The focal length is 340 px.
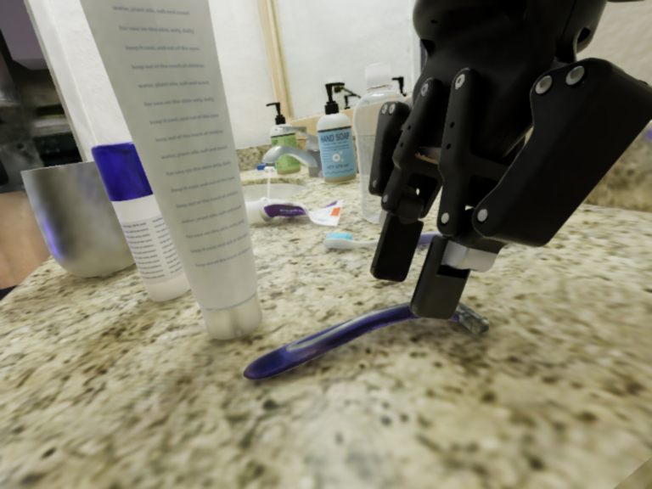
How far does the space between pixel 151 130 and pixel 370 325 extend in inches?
5.66

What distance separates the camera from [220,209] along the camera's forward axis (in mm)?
181

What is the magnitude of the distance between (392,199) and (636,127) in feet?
0.327

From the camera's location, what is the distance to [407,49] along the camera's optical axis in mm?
539

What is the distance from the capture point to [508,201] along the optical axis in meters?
0.111

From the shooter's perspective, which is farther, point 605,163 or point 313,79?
point 313,79

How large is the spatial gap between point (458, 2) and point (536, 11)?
0.091 ft

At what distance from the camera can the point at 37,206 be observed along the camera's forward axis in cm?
30.1

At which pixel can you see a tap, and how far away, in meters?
(310, 160), 0.778 meters

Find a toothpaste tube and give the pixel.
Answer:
[273, 205]

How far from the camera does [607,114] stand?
3.77 inches

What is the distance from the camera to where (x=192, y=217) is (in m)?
0.175

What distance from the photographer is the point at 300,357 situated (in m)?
0.161

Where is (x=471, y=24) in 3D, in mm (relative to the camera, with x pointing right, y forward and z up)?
(60, 140, 91)

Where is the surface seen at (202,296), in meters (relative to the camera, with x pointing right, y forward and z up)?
(-0.070, 0.190, -0.029)

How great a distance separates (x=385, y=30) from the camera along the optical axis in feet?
1.882

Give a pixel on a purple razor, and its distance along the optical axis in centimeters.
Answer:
[325, 345], 16.4 centimeters

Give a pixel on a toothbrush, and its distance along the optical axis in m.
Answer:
(334,242), 0.313 m

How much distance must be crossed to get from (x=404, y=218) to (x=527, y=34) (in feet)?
0.310

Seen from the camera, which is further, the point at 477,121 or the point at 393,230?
the point at 393,230

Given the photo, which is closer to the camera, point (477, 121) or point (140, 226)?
point (477, 121)
